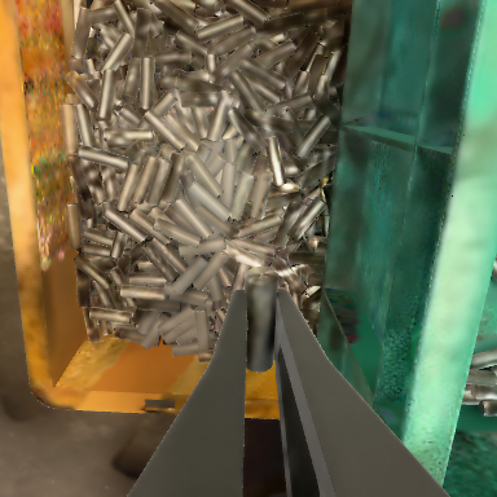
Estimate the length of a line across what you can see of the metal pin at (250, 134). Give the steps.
Actual size ≈ 3.3 cm
Edges: (230, 111), (263, 149)
Size in the image = √((263 - 230)² + (149 - 111)²) = 50 px
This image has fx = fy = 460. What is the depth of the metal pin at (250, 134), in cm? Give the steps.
Distance = focal length × actual size / size in the image = 460 × 3.3 / 50 = 30.4 cm
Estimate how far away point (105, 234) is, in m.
0.342
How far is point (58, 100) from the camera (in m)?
0.307
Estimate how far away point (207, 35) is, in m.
0.308
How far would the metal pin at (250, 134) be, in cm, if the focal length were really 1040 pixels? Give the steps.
Distance = focal length × actual size / size in the image = 1040 × 3.3 / 50 = 68.6 cm
